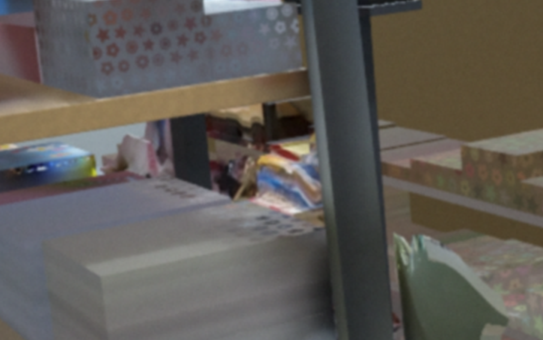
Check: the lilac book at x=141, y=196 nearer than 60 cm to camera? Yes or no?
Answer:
no
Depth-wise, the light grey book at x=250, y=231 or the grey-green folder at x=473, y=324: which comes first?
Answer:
the grey-green folder
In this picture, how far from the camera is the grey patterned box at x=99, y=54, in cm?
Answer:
105.8 cm
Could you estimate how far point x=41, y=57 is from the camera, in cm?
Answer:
118.5 cm
